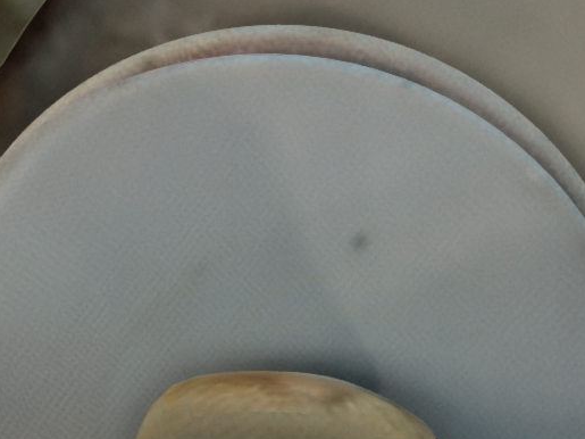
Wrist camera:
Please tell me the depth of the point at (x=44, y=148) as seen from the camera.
From the lens, the point at (x=44, y=148) is about 121 mm away.
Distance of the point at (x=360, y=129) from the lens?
The estimated depth of the point at (x=360, y=129) from the camera is 121 mm.
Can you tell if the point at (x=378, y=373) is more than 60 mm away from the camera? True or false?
True
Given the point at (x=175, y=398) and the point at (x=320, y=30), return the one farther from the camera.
Given the point at (x=175, y=398) and the point at (x=320, y=30), the farther one from the lens is the point at (x=320, y=30).
